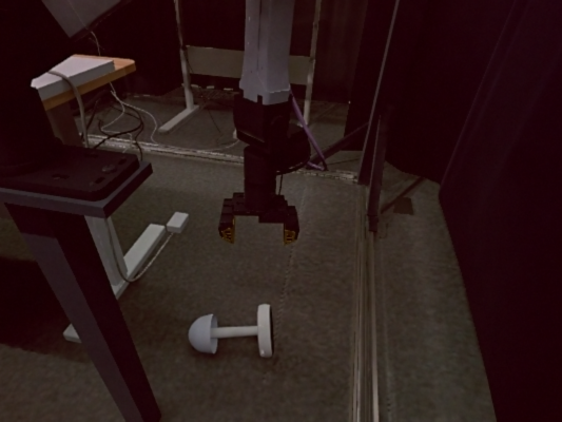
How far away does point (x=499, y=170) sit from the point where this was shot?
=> about 0.918 m
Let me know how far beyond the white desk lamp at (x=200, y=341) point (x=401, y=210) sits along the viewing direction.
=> about 0.577 m
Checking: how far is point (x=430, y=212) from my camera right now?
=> about 1.316 m
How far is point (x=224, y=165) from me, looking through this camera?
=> about 1.537 m
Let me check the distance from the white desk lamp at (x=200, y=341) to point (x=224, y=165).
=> about 0.957 m
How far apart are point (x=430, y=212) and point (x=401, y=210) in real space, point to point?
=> about 0.118 m
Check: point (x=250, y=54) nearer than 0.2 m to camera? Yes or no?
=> no
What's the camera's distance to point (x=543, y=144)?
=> about 0.750 m
